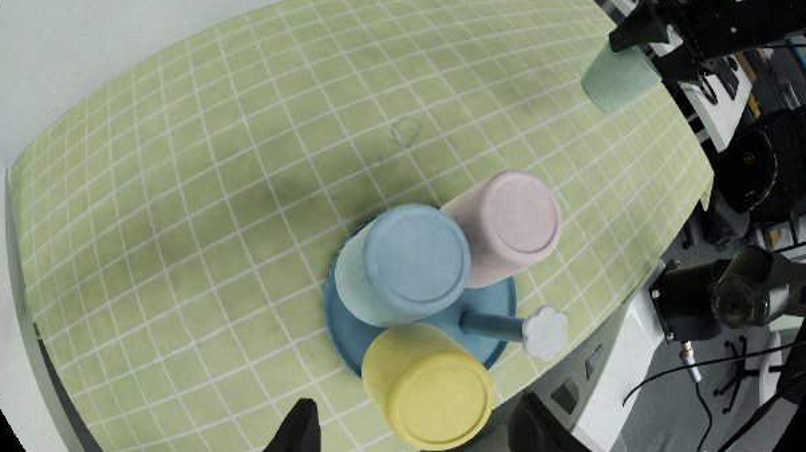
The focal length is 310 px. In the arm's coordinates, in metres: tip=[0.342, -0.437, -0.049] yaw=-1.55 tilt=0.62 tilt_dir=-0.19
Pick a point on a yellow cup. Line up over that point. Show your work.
Yellow cup: pixel (429, 388)
Going straight down, the gripper lands at: (404, 388)
Offset right in the image ≈ 0.012 m
Offset up in the image ≈ -0.001 m
Image right, in the arm's axes = (cos(yaw), sin(yaw)) = (cos(-1.55), sin(-1.55)) = (0.021, -1.000)
Image up, in the arm's axes = (-sin(yaw), cos(yaw)) = (1.000, 0.021)
Move = offset right · image right + offset up · image up = 0.012 · (0.021, -1.000) + (-0.001) · (1.000, 0.021) = (-0.001, -0.012) m
New position = tip + move = (0.342, -0.437) + (-0.001, -0.012) = (0.341, -0.449) m
Distance to move = √((-0.001)² + (-0.012)²) = 0.012 m
Lined up before moving (within 0.02 m)? 0.012 < 0.02, so yes
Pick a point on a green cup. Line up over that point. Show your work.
Green cup: pixel (613, 82)
Going straight down, the gripper lands at: (404, 388)
Offset right in the image ≈ 0.231 m
Offset up in the image ≈ 0.246 m
Image right, in the arm's axes = (cos(yaw), sin(yaw)) = (cos(-1.55), sin(-1.55)) = (0.021, -1.000)
Image up, in the arm's axes = (-sin(yaw), cos(yaw)) = (1.000, 0.021)
Move = offset right · image right + offset up · image up = 0.231 · (0.021, -1.000) + 0.246 · (1.000, 0.021) = (0.251, -0.226) m
New position = tip + move = (0.342, -0.437) + (0.251, -0.226) = (0.593, -0.663) m
Distance to move = √(0.251² + (-0.226)²) = 0.338 m
Lined up before moving (within 0.02 m)? 0.338 ≥ 0.02, so no
